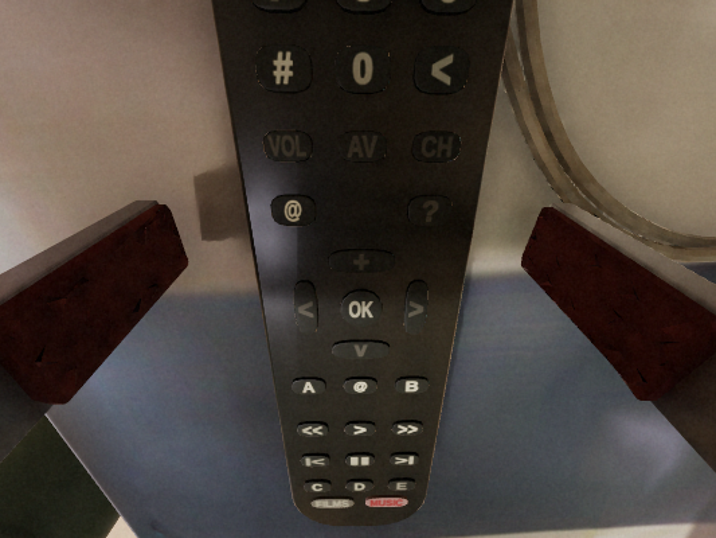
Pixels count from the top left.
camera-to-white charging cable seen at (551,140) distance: 73 millimeters.
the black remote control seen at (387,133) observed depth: 58 millimeters.
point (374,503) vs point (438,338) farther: Point (374,503).
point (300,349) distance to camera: 79 millimeters.
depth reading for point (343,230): 66 millimeters.
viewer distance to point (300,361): 81 millimeters.
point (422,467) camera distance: 100 millimeters.
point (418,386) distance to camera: 83 millimeters.
